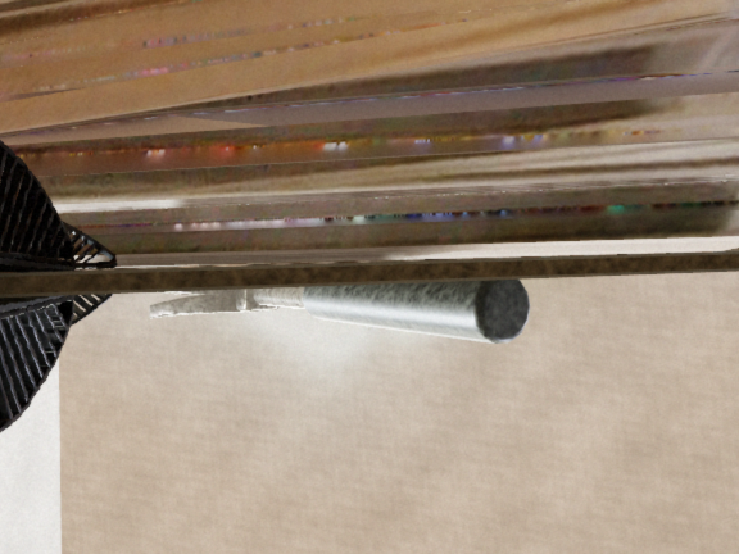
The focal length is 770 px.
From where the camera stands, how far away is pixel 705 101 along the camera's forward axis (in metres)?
0.351

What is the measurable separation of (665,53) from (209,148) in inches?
9.23

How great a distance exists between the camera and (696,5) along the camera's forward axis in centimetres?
36.2

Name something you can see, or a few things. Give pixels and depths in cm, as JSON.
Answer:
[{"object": "flat panel", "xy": [690, 260], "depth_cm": 18.2}]

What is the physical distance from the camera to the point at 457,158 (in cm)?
36.7

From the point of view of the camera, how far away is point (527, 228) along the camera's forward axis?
1.236 ft

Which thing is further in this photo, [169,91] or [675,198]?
[169,91]

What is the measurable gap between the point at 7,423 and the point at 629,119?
11.90 inches

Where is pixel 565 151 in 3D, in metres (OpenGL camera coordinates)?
(0.090, 0.058, -0.356)

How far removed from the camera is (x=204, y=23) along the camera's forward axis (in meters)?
0.450

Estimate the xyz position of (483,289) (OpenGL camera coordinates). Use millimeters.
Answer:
(39, -4, -267)

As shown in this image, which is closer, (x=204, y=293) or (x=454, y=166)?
(x=454, y=166)

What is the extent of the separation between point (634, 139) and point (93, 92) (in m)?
0.299

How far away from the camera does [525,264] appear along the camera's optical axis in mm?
173

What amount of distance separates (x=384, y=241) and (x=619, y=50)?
147mm

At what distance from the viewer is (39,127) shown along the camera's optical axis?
45.0 centimetres

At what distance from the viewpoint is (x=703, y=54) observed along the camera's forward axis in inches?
14.26

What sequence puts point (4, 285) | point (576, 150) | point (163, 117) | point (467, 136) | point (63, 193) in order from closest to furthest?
1. point (4, 285)
2. point (576, 150)
3. point (467, 136)
4. point (63, 193)
5. point (163, 117)
